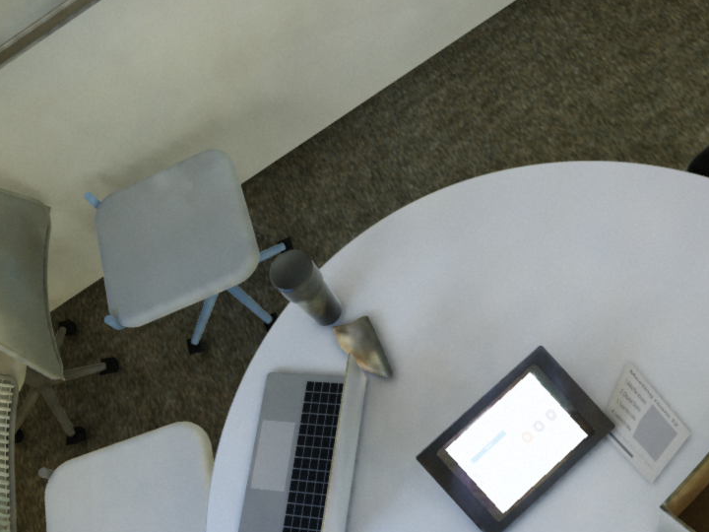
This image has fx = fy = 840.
Question: Kindly provide the distance between the point at (60, 479) and the shiny pouch located at (375, 362). (in metres) Digits only.
Answer: 0.95

Question: Give the depth of the laptop located at (315, 473) relative to the camera. (in metres) Digits only.
Answer: 1.61

Question: I'd like to know the distance between the laptop located at (315, 473) and the tablet located at (499, 432). (in metres) Digits only.
Answer: 0.38

Question: What's the length of the vector from the grey bottle located at (288, 268) to the flat rectangular printed card located at (653, 426)? (in metres) Digits only.
Answer: 0.72

Question: Between the tablet located at (499, 432) and the point at (60, 479), which is nearer the lens?
Answer: tablet located at (499, 432)

Question: distance camera the shiny pouch located at (375, 362)
(in metres) Digits only.
Answer: 1.66

Question: I'm trying to figure out if the point at (129, 11) or the flat rectangular printed card located at (653, 426) is closer to the camera. Which?
Answer: flat rectangular printed card located at (653, 426)

Question: Depth ordering question: the point at (72, 406) in front of the point at (368, 443) relative to the camera?
Answer: no

